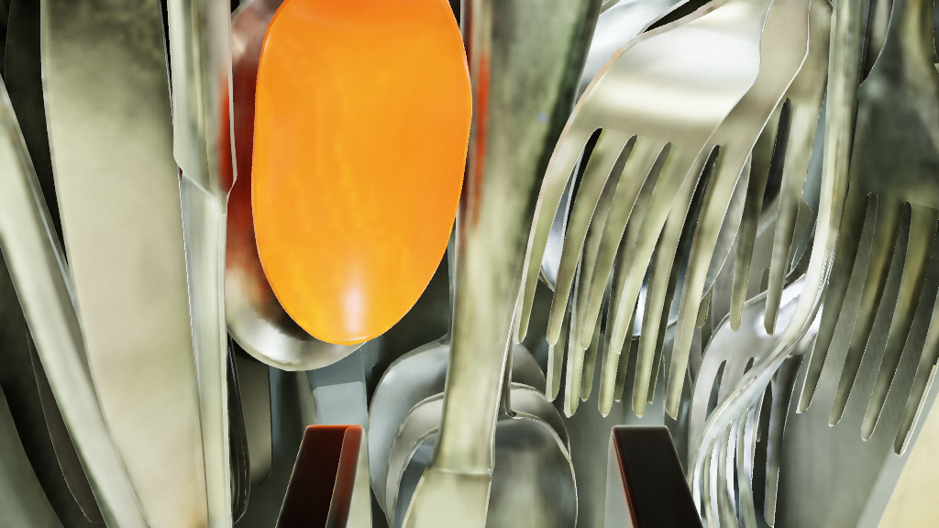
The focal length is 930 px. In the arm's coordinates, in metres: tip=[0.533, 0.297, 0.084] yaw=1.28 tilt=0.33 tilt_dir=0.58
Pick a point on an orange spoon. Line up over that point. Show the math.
Orange spoon: pixel (363, 122)
Where the gripper would land: (411, 274)
Error right in the picture ≈ -0.005 m
Error up in the picture ≈ 0.024 m
Picture right, in the arm's axes = (cos(yaw), sin(yaw)) = (cos(1.28), sin(1.28)) = (0.287, 0.958)
Picture up, in the arm's axes = (-sin(yaw), cos(yaw)) = (-0.958, 0.287)
Move = error right × picture right + error up × picture up = -0.005 × (0.287, 0.958) + 0.024 × (-0.958, 0.287) = (-0.024, 0.002) m
Goal = tip + move = (0.533, 0.297) + (-0.024, 0.002) = (0.509, 0.299) m
Length of the move = √((-0.024)² + 0.002²) = 0.024 m
Lined up to begin with (within 0.02 m)? 0.024 ≥ 0.02, so no
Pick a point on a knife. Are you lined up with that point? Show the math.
Knife: pixel (48, 300)
Where the gripper would land: (411, 274)
Error right in the picture ≈ -0.057 m
Error up in the picture ≈ -0.002 m
Picture right, in the arm's axes = (cos(yaw), sin(yaw)) = (cos(1.28), sin(1.28)) = (0.287, 0.958)
Picture up, in the arm's axes = (-sin(yaw), cos(yaw)) = (-0.958, 0.287)
Move = error right × picture right + error up × picture up = -0.057 × (0.287, 0.958) + (-0.002) × (-0.958, 0.287) = (-0.014, -0.055) m
Goal = tip + move = (0.533, 0.297) + (-0.014, -0.055) = (0.519, 0.242) m
Length of the move = √((-0.014)² + (-0.055)²) = 0.057 m
Lined up (within 0.02 m)? 0.057 ≥ 0.02, so no
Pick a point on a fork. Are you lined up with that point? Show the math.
Fork: pixel (747, 401)
Where the gripper would land: (411, 274)
Error right in the picture ≈ 0.080 m
Error up in the picture ≈ -0.062 m
Picture right, in the arm's axes = (cos(yaw), sin(yaw)) = (cos(1.28), sin(1.28)) = (0.287, 0.958)
Picture up, in the arm's axes = (-sin(yaw), cos(yaw)) = (-0.958, 0.287)
Move = error right × picture right + error up × picture up = 0.080 × (0.287, 0.958) + (-0.062) × (-0.958, 0.287) = (0.082, 0.059) m
Goal = tip + move = (0.533, 0.297) + (0.082, 0.059) = (0.615, 0.356) m
Length of the move = √(0.082² + 0.059²) = 0.101 m
Lined up (within 0.02 m)? 0.101 ≥ 0.02, so no
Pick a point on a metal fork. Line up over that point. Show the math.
Metal fork: pixel (644, 81)
Where the gripper would land: (411, 274)
Error right in the picture ≈ 0.036 m
Error up in the picture ≈ 0.030 m
Picture right, in the arm's axes = (cos(yaw), sin(yaw)) = (cos(1.28), sin(1.28)) = (0.287, 0.958)
Picture up, in the arm's axes = (-sin(yaw), cos(yaw)) = (-0.958, 0.287)
Move = error right × picture right + error up × picture up = 0.036 × (0.287, 0.958) + 0.030 × (-0.958, 0.287) = (-0.018, 0.043) m
Goal = tip + move = (0.533, 0.297) + (-0.018, 0.043) = (0.515, 0.340) m
Length of the move = √((-0.018)² + 0.043²) = 0.047 m
Lined up to begin with (within 0.02 m)? 0.047 ≥ 0.02, so no
